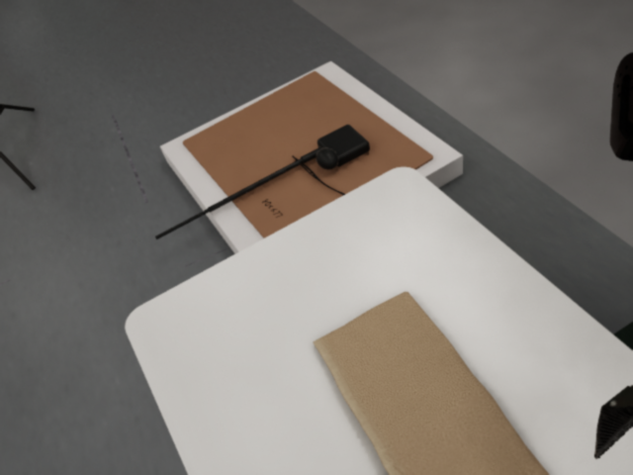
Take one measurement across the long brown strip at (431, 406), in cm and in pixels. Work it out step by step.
Real size ~ 16.9 cm
Opposite edges: (374, 449), (474, 376)
Size in pixels = sqrt((474 - 374)**2 + (449 - 376)**2) = 124 px
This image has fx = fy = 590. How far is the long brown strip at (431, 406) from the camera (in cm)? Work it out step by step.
Distance = focal length * real size / size in pixels = 590 * 16.9 / 124 = 80.4 cm
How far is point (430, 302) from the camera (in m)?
0.92
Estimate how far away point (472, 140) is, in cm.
231.1
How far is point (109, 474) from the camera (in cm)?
165.9
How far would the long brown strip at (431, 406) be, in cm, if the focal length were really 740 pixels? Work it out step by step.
Distance = focal length * real size / size in pixels = 740 * 16.9 / 124 = 100.9 cm
